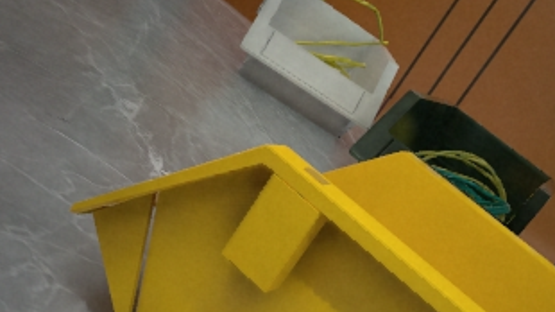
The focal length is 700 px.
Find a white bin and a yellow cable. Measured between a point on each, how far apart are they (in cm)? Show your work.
White bin: pixel (310, 99), depth ≈ 58.5 cm
Yellow cable: pixel (498, 185), depth ≈ 54.2 cm
Gap in the image plane ≈ 16.5 cm
Depth gap = 58.5 - 54.2 = 4.3 cm
Total distance = √(gap in the image plane² + depth gap²) = √(16.5² + 4.3²) = 17.1 cm
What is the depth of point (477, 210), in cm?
26.1
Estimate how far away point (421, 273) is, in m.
0.157
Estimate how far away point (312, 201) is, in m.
0.165
